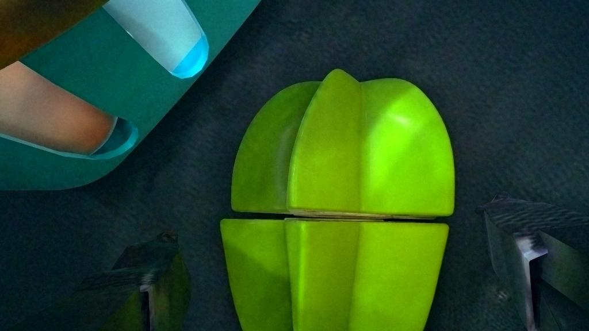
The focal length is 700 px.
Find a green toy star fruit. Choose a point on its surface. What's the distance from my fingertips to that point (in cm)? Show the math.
Where the fingertips would meet: at (327, 227), depth: about 15.7 cm
Green toy star fruit: at (398, 132), depth: about 14.5 cm
Forward = object depth - fingertip depth = 14.5 - 15.7 = -1.2 cm
Right of the fingertips: about 1.4 cm
Down from the fingertips: about -2.1 cm
Total distance = sqrt(forward^2 + right^2 + down^2) = sqrt((-1.2)^2 + 1.4^2 + (-2.1)^2) = 2.8 cm
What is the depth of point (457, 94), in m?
0.181
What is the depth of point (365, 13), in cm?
19.3
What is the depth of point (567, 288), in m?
0.117
